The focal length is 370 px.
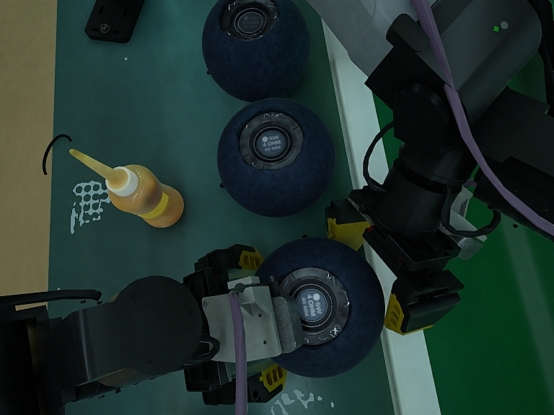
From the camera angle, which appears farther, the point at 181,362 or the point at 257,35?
the point at 257,35

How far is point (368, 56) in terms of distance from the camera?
0.218 m

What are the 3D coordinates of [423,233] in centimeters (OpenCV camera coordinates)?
(12.0, 2.2, 30.5)

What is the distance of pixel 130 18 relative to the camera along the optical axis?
1.793 feet

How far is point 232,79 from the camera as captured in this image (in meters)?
0.421

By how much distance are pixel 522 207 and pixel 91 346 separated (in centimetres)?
22.5

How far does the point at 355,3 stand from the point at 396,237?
0.178 m

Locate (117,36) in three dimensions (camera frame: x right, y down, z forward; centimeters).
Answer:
(-23.2, -25.0, 54.1)

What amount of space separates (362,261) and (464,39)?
0.199m

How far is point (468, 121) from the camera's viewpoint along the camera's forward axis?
0.200 metres

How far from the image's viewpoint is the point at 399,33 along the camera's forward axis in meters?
0.187

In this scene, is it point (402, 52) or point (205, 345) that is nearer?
point (402, 52)

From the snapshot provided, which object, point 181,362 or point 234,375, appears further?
point 234,375

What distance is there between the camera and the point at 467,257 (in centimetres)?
36.7

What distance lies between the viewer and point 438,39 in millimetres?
186

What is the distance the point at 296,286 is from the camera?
330mm

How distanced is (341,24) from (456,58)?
2.73 inches
